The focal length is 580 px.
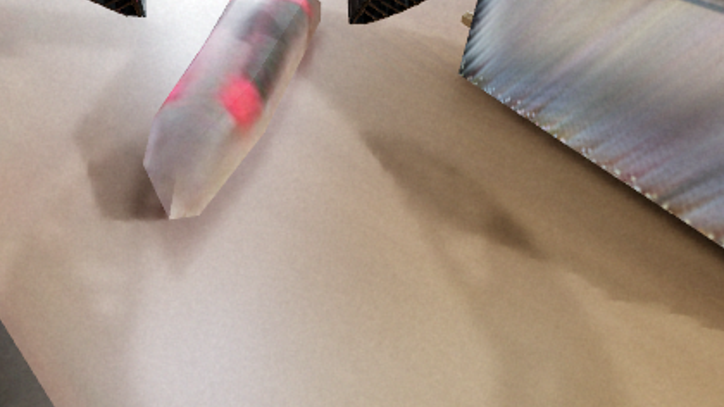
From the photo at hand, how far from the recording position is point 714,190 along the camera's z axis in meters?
0.159

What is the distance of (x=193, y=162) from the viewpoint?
0.459 ft

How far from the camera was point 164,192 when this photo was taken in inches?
5.21

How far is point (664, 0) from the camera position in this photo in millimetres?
162

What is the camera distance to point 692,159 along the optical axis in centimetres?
16.3

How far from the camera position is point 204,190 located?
14.1cm

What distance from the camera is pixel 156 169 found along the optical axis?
13.9 cm

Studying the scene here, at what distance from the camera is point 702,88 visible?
0.157m
